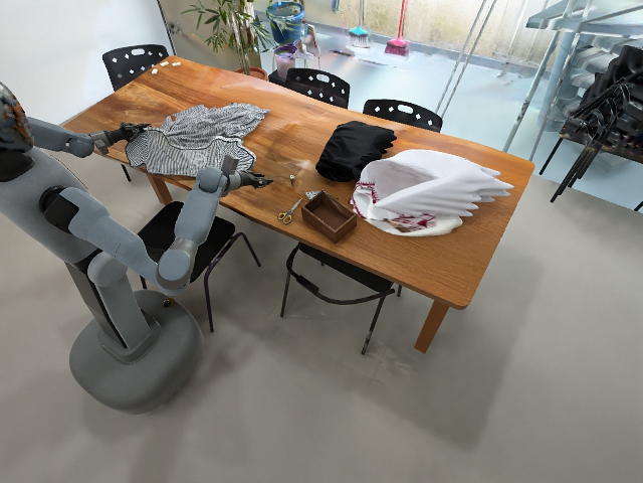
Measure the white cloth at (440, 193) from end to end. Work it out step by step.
Real size ≈ 67.0 cm
Edges: (351, 193), (510, 193)
Apparent size = 510 − 351 = 159 px
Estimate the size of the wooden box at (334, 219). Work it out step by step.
Real size ≈ 21.8 cm
Edges: (309, 200), (349, 231)
Apparent size = √((349 − 309)² + (231 − 200)²) = 51 px
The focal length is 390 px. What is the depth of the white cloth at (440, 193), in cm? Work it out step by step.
Depth = focal length × real size / apparent size = 390 × 67.0 / 159 = 164.3 cm
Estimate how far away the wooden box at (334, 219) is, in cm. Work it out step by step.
Depth = focal length × real size / apparent size = 390 × 21.8 / 51 = 166.7 cm
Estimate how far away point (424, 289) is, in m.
1.47
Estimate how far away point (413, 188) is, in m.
1.57
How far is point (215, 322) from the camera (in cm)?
222.9
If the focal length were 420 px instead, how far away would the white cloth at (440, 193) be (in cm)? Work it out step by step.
Depth = focal length × real size / apparent size = 420 × 67.0 / 159 = 177.0 cm
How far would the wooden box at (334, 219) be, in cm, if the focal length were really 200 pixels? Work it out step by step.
Depth = focal length × real size / apparent size = 200 × 21.8 / 51 = 85.5 cm
